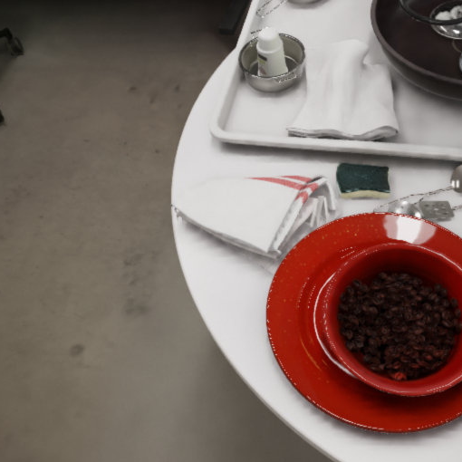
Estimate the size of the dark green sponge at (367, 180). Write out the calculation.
True size ~ 6.6 cm
Endpoints: (336, 180), (388, 180)
Apparent size = 388 - 336 = 52 px
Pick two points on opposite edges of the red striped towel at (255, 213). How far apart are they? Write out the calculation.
True size ~ 11.4 cm
Endpoints: (254, 177), (258, 265)
Apparent size = sqrt((258 - 254)**2 + (265 - 177)**2) = 88 px
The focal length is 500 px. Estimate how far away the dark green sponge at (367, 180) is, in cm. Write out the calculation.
Distance = focal length * true size / apparent size = 500 * 6.6 / 52 = 63.5 cm
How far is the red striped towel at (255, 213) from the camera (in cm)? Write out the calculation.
Distance = focal length * true size / apparent size = 500 * 11.4 / 88 = 64.8 cm
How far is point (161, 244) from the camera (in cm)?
154.2
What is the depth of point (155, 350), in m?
1.372
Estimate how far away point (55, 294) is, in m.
1.500
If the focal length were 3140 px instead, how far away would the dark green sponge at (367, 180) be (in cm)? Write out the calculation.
Distance = focal length * true size / apparent size = 3140 * 6.6 / 52 = 398.5 cm
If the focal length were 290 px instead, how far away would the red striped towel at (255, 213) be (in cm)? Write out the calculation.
Distance = focal length * true size / apparent size = 290 * 11.4 / 88 = 37.6 cm
